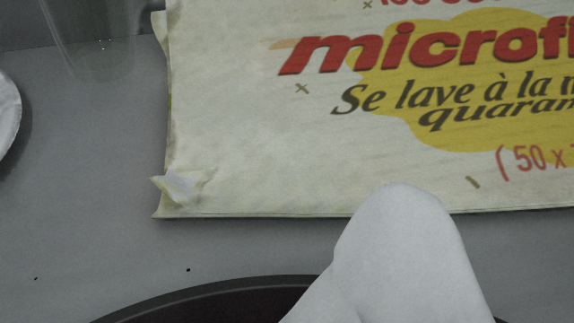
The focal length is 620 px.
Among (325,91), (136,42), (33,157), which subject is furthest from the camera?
(136,42)

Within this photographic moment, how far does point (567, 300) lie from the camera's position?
0.32 meters

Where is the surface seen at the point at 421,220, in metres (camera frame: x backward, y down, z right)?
(-0.151, 0.014, 0.033)

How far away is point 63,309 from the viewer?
325mm

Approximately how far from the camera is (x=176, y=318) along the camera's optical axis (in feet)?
0.85

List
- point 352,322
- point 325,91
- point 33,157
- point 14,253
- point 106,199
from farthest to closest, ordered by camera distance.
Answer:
1. point 325,91
2. point 33,157
3. point 106,199
4. point 14,253
5. point 352,322

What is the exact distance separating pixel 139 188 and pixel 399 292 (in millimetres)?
277

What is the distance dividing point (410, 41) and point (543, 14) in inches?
4.94

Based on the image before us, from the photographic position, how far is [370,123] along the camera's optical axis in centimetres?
42.3

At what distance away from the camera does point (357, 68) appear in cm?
47.6

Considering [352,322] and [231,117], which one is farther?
[231,117]

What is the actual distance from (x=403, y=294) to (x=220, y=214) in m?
0.23

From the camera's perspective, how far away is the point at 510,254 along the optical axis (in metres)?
0.35

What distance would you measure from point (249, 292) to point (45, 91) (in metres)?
0.29

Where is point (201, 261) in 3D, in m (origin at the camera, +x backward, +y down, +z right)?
(-0.347, 0.056, -0.048)

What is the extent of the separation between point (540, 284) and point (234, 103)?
22.9 cm

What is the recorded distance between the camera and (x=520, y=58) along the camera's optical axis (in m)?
0.48

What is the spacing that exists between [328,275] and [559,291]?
0.21 metres

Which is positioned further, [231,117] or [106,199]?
[231,117]

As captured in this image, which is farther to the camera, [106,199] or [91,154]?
[91,154]

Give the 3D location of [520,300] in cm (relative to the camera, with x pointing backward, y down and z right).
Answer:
(-32.4, 7.2, 12.1)

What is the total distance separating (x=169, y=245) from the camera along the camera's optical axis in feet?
1.17

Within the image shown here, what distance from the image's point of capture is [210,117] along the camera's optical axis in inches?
16.81
